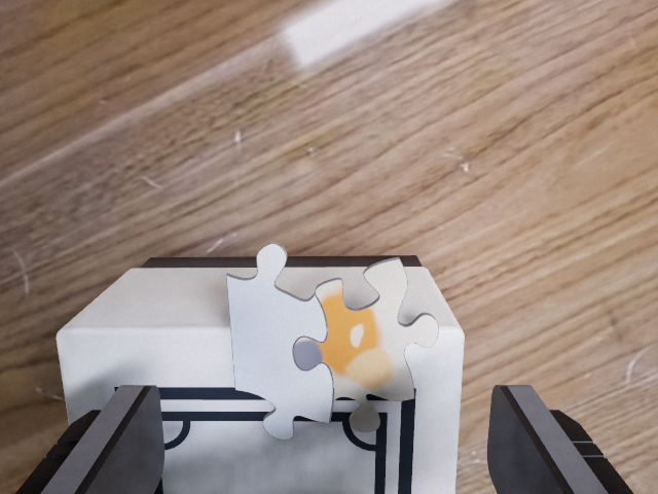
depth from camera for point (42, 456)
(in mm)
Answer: The depth is 262 millimetres.
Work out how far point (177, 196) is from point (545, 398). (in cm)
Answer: approx 18.7 centimetres
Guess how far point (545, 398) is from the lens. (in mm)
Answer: Depth: 254 millimetres.
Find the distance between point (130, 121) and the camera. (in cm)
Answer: It's 22.1 centimetres away.
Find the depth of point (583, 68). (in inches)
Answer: The camera is 8.5 inches from point (583, 68).
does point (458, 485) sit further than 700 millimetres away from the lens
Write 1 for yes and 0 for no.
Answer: 0
